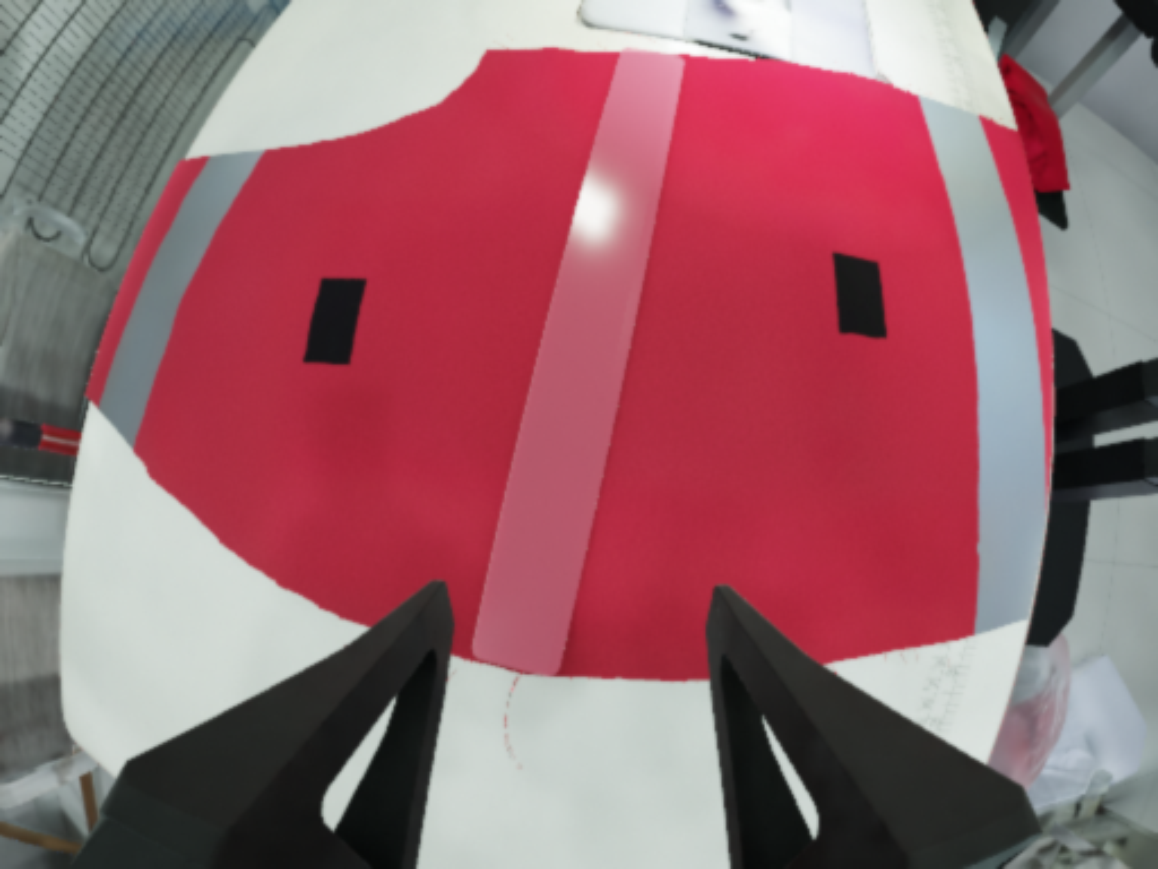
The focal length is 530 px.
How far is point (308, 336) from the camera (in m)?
0.214
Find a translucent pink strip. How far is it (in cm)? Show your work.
Location: (521, 582)
Edge pixels: (538, 349), (625, 368)
Apparent size = √((625 - 538)² + (368 - 349)²) = 89 px
Real size ≈ 3.5 cm
Distance = focal length · real size / apparent size = 530 · 3.5 / 89 = 20.8 cm
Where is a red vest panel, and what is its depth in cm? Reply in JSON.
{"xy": [869, 222], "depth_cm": 21.1}
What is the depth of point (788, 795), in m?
0.076
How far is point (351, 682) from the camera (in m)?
0.063
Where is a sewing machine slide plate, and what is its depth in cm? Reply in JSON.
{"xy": [731, 35], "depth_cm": 23.0}
